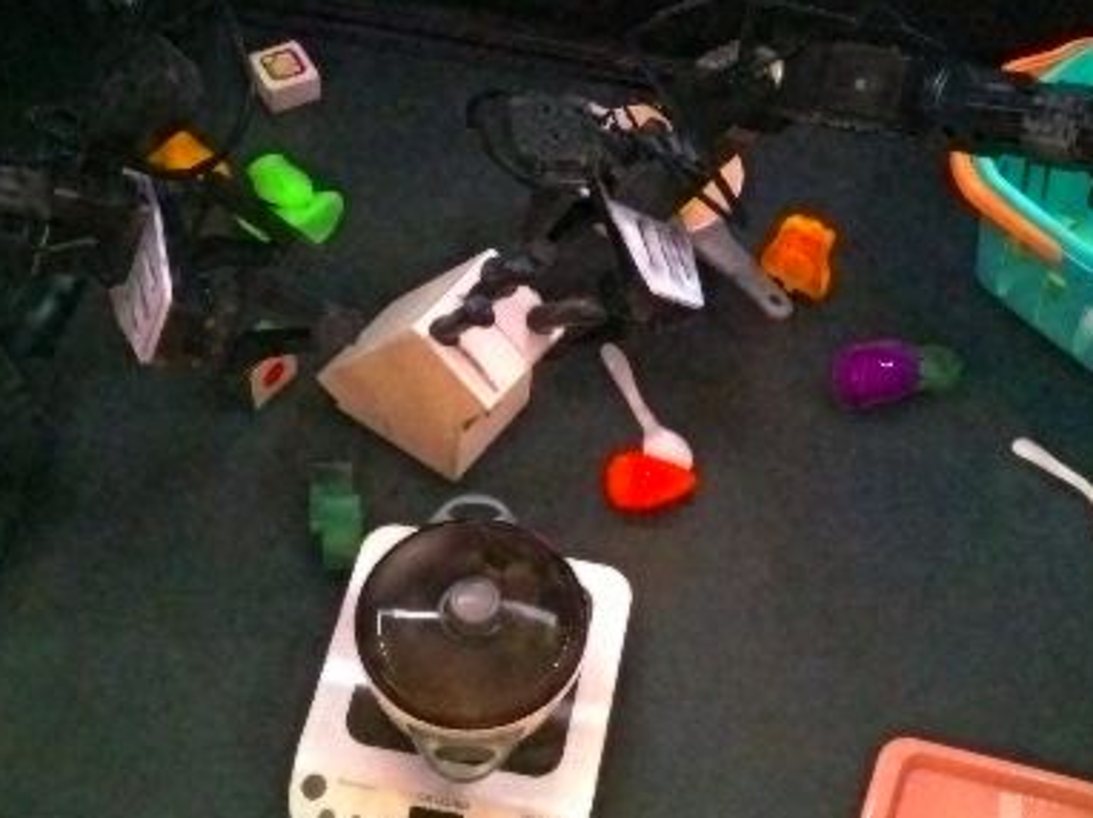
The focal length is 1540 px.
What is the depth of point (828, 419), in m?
0.984
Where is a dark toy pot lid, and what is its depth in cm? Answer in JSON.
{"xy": [436, 616], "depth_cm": 76.4}
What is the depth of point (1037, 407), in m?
1.009
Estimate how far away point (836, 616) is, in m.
0.905
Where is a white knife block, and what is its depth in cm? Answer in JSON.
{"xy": [387, 378], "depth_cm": 87.7}
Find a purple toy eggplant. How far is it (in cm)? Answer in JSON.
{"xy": [939, 370], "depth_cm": 98.6}
